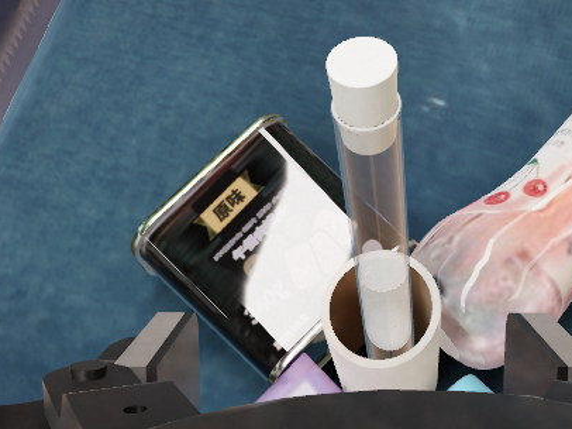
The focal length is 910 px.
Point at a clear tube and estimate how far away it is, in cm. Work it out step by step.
Pixel: (386, 198)
Edges: (349, 231), (407, 223)
Size in pixels = √((407 − 349)² + (231 − 223)²) = 59 px
Physical size ≈ 1.9 cm
Depth = focal length × physical size ÷ size in pixels = 910 × 1.9 ÷ 59 = 29.3 cm
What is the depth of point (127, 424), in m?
0.092
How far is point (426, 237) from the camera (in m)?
0.401
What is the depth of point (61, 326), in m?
0.452
